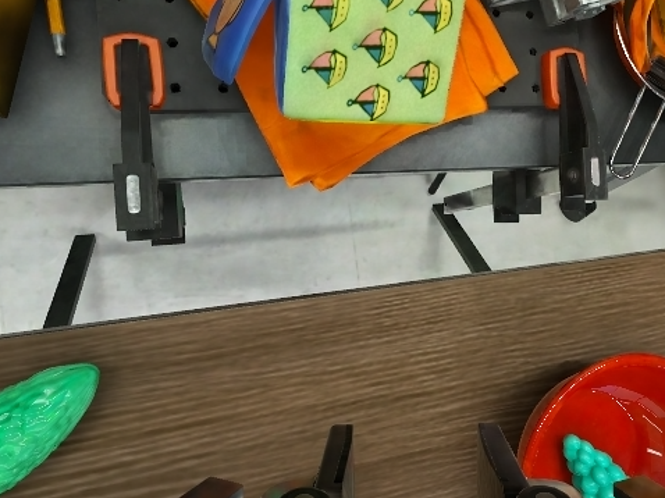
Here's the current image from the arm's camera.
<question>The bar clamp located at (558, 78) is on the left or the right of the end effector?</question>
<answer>right</answer>
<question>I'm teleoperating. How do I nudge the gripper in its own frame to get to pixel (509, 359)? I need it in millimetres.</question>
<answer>right 74 / down 33 / forward 204</answer>
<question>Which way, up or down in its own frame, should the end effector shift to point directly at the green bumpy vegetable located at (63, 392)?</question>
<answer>down</answer>
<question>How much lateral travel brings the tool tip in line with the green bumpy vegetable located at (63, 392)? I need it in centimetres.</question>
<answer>left 16.7</answer>
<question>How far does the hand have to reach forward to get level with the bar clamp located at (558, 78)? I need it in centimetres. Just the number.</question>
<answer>19.6</answer>
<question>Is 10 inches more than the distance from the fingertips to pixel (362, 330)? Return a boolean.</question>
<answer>true</answer>
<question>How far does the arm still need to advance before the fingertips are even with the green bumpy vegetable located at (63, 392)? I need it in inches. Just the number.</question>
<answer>3.9</answer>
